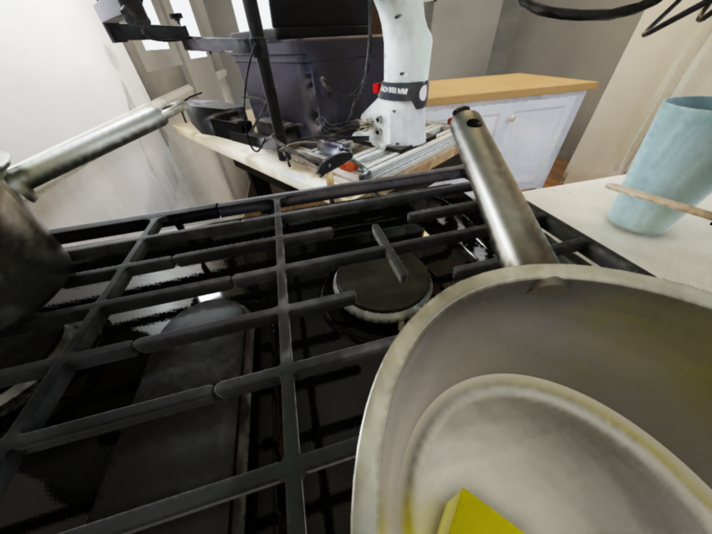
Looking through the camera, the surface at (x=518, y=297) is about 10.8 centimeters away.
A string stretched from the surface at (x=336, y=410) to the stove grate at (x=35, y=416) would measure 18.2 centimeters.
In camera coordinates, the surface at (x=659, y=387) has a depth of 10.7 centimeters.
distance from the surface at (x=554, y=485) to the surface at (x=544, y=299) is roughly 8.2 centimeters
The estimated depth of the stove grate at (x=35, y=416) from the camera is 14.9 centimeters.
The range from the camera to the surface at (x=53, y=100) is 64.6 centimeters.
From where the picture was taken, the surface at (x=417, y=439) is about 12.5 centimeters away.
